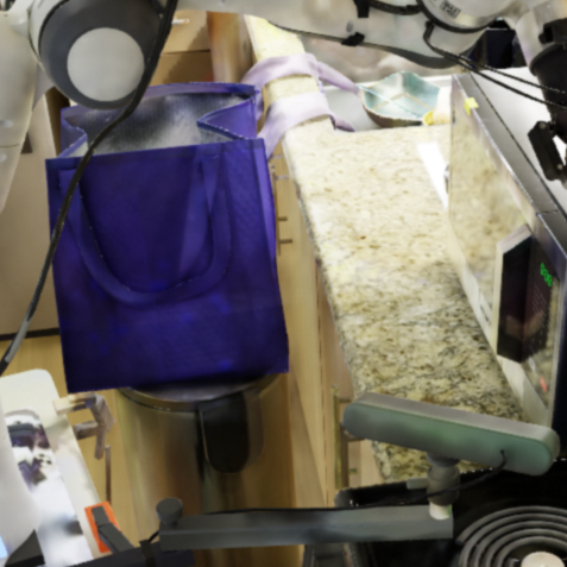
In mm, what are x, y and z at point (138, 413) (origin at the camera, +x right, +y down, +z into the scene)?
(-226, 203, 1934)

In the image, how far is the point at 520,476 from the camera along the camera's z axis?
1300 millimetres

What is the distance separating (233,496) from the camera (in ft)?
6.574

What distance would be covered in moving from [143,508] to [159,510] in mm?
1105

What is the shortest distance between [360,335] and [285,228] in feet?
3.318

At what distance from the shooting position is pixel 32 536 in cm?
145.2

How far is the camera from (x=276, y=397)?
197.4cm

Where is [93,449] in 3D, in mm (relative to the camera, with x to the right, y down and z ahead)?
(-432, 380, 2821)

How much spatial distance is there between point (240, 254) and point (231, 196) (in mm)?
93

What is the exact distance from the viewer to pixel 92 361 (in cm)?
188.4

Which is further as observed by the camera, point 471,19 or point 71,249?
point 71,249

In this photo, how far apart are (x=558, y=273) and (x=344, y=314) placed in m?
0.468

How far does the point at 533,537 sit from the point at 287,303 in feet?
5.429

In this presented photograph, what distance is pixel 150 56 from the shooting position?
1.120 meters

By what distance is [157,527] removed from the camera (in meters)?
2.068

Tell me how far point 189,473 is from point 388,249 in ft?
1.607

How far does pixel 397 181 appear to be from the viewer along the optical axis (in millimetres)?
1999

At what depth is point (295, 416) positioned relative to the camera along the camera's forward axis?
9.446ft

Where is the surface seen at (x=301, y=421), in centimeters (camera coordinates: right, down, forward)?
(4.1, 32.3, 286.3)
